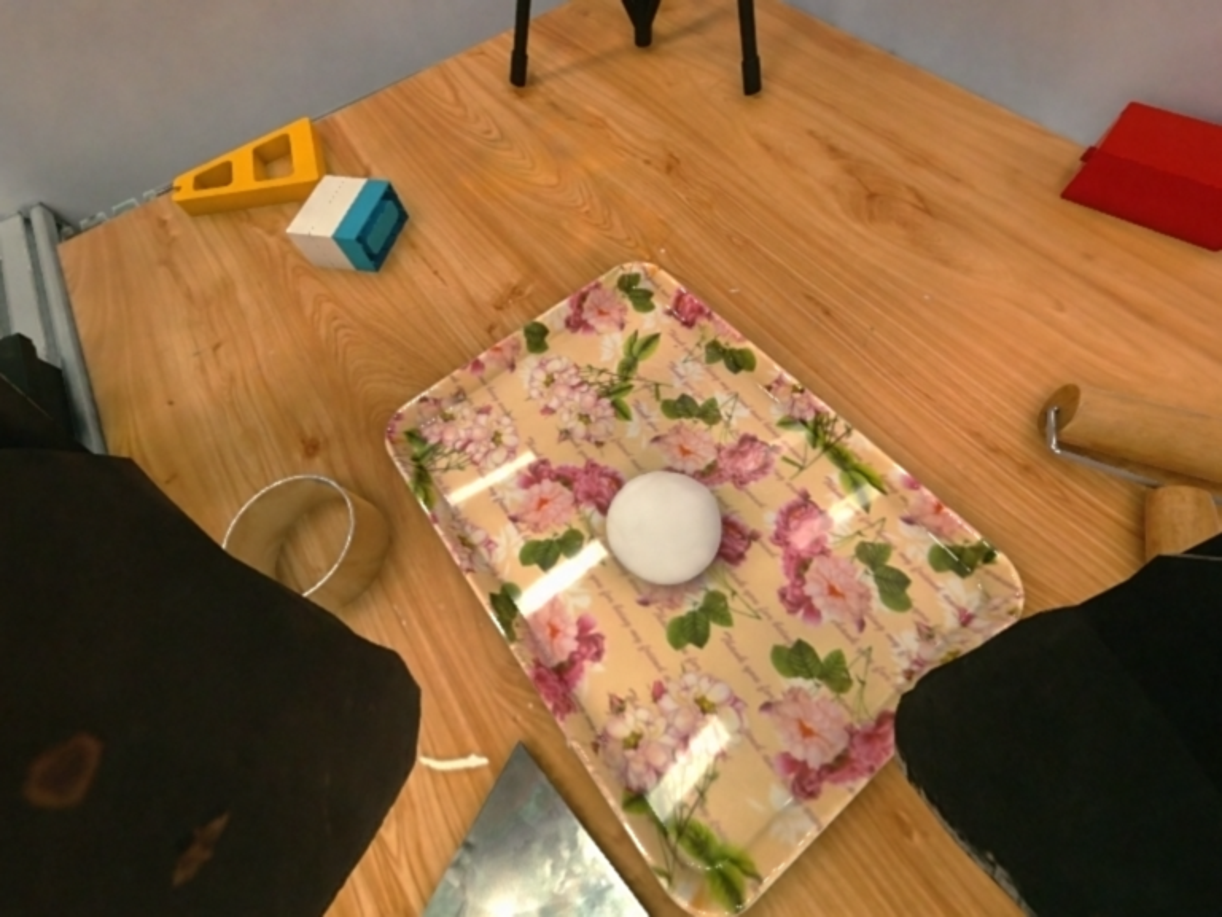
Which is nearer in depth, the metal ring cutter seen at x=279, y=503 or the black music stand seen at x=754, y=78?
metal ring cutter
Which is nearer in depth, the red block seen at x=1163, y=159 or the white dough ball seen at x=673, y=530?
white dough ball
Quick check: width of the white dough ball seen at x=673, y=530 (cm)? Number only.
5.7
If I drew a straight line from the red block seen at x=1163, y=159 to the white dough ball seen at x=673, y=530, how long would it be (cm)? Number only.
40.4
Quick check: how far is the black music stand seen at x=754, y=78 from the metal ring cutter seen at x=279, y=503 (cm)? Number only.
49.3
